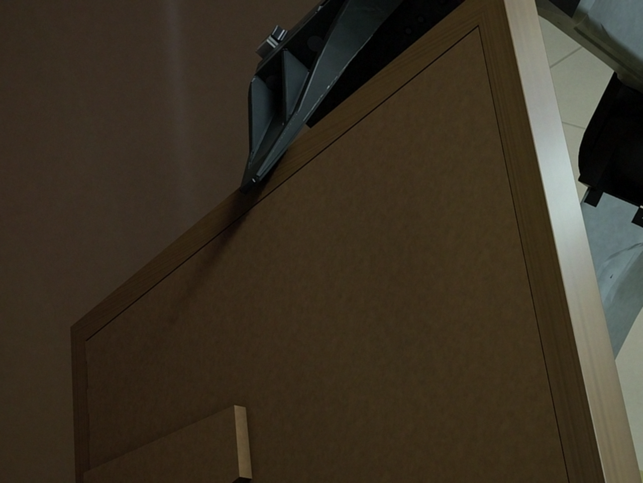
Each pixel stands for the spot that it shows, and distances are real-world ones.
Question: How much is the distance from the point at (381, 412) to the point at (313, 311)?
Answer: 66 millimetres

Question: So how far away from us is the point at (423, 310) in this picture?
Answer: 575 millimetres

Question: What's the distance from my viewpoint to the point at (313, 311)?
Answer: 631 millimetres

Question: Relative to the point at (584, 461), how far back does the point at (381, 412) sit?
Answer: 87 millimetres

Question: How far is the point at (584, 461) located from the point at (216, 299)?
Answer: 241 millimetres

